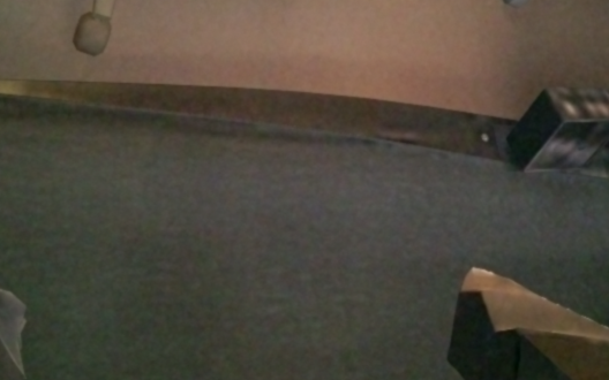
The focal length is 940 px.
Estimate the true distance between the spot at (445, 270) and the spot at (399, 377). About 6.9 centimetres.
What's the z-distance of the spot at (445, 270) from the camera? About 50.2 centimetres.
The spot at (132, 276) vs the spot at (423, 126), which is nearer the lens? The spot at (132, 276).
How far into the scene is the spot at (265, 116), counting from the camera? About 48.3 centimetres.
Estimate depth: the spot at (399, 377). About 46.5 centimetres.
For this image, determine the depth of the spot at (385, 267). About 48.4 centimetres.
